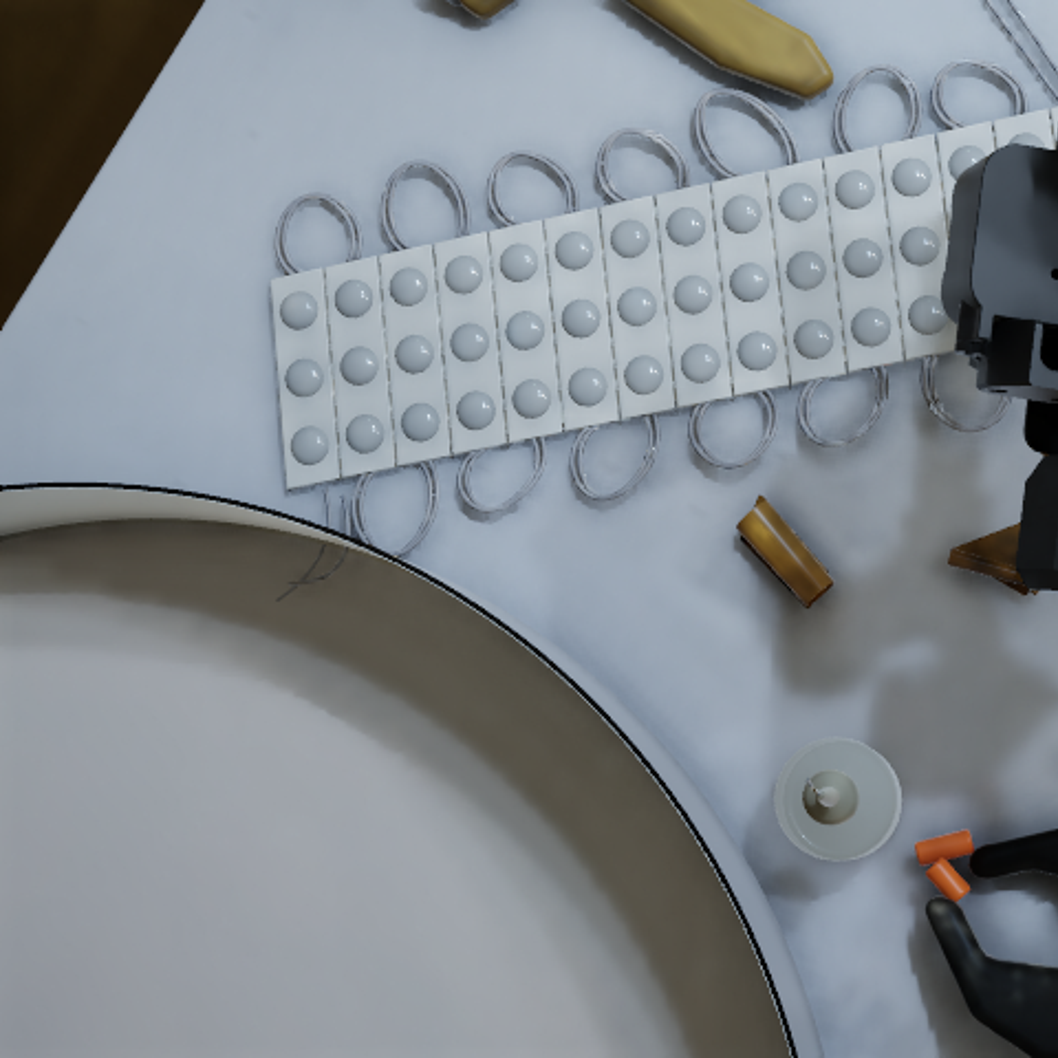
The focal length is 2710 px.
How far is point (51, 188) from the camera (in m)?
1.18
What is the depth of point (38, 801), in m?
0.97
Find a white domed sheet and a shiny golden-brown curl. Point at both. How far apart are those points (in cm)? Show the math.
White domed sheet: at (481, 329), depth ≈ 96.5 cm
Shiny golden-brown curl: at (761, 536), depth ≈ 93.7 cm
Gap in the image plane ≈ 12.4 cm
Depth gap = 96.5 − 93.7 = 2.8 cm
Distance = √(gap in the image plane² + depth gap²) = √(12.4² + 2.8²) = 12.7 cm
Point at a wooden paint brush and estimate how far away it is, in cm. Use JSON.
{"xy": [748, 27], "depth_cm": 96.1}
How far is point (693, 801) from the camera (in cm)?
89.5
